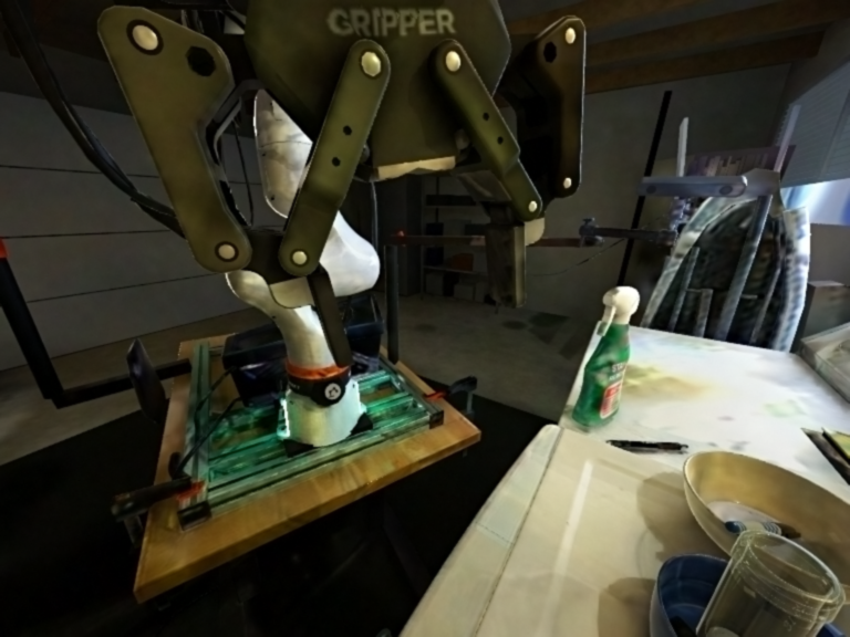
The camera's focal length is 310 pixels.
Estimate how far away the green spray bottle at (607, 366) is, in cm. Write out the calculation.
Physical size ≈ 20.0 cm
Endpoints: (590, 426), (620, 324)
Size in the image = sqrt((620 - 590)^2 + (426 - 324)^2) = 106 px
Distance = focal length * physical size / size in the image = 310 * 20.0 / 106 = 58.5 cm
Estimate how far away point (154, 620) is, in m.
1.063
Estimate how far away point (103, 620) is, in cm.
106.1
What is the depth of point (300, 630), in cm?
104.3
